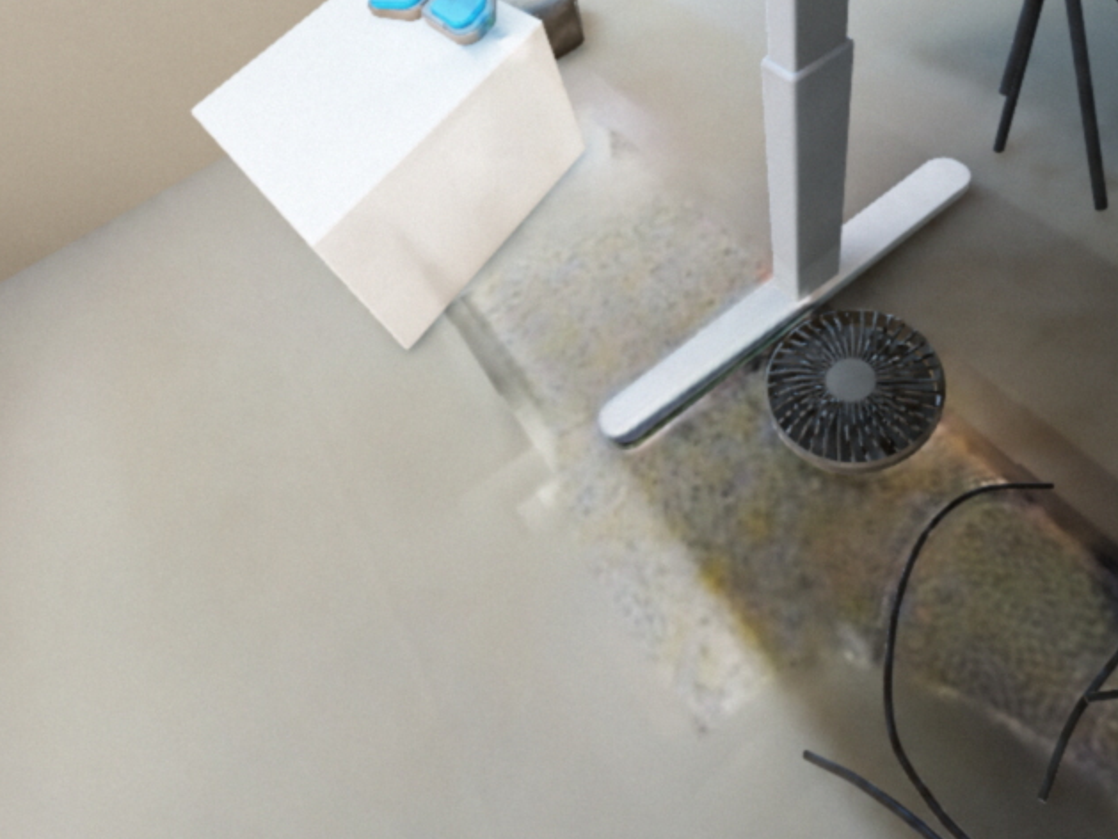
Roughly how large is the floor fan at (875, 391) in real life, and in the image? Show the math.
Real span: about 20.7 cm
Edge pixels: (764, 391), (945, 391)
Apparent span = 945 - 764 = 181 px
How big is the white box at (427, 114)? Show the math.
Real span: about 48.2 cm
Edge pixels: (298, 231), (535, 17)
Apparent span = sqrt((535 - 298)^2 + (231 - 17)^2) = 319 px
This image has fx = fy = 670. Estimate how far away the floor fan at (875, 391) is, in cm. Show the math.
Distance = focal length * real span / apparent span = 670 * 20.7 / 181 = 76.6 cm
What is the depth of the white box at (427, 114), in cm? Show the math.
Distance = focal length * real span / apparent span = 670 * 48.2 / 319 = 101.2 cm
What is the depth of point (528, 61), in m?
1.032
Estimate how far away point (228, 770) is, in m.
0.769
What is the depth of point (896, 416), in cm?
74.8
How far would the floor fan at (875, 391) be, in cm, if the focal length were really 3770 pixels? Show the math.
Distance = focal length * real span / apparent span = 3770 * 20.7 / 181 = 431.2 cm
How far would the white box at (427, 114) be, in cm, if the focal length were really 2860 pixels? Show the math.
Distance = focal length * real span / apparent span = 2860 * 48.2 / 319 = 432.1 cm
